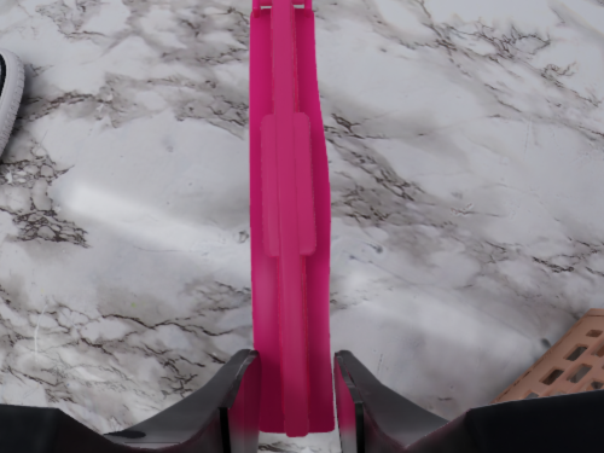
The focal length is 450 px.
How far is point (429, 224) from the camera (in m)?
0.257
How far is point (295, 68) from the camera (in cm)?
14.6
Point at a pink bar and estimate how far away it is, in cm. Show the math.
Pixel: (277, 57)
Endpoints: (250, 213), (330, 211)
Apparent size = √((330 - 250)² + (213 - 211)²) = 80 px
True size ≈ 2.7 cm
Depth = focal length × true size / apparent size = 450 × 2.7 / 80 = 15.2 cm
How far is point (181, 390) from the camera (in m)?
0.264
